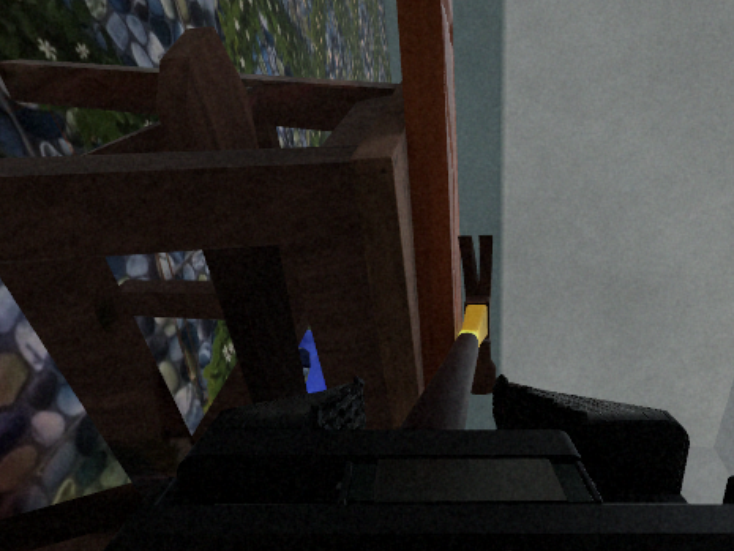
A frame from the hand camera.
the small wooden stool @ 338,232 camera range: 224 mm
the brown wooden board @ 438,193 distance from viewpoint: 247 mm
range to the spot at 291,480: 83 mm
closer to viewer the spot at 392,267 vs the spot at 633,518: the spot at 633,518
the spot at 403,139 depth (from camera): 232 mm
depth to the spot at 434,460: 79 mm
lens-to-spot at 316,401 distance: 111 mm
